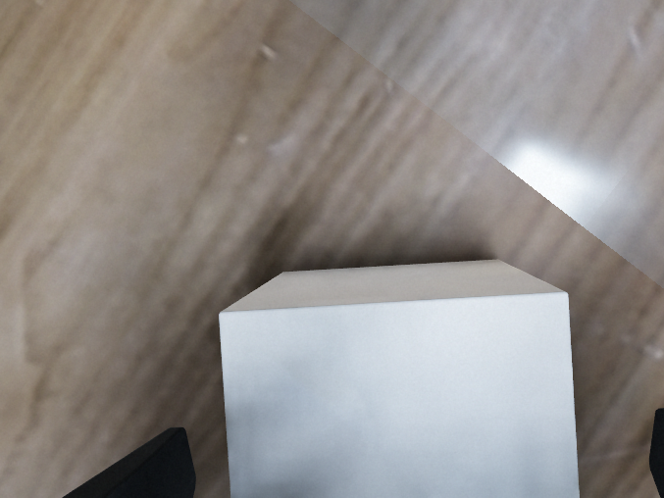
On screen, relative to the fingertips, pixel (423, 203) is higher.
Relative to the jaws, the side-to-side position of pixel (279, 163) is 33 millimetres to the left.
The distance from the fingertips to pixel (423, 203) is 55 millimetres.
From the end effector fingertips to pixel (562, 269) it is 56 millimetres.
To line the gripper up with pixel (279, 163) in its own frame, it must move 43 millimetres up.
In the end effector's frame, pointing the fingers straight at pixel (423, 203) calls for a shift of 3 millimetres to the right and 34 millimetres up.
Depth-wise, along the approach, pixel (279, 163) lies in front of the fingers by 47 millimetres.
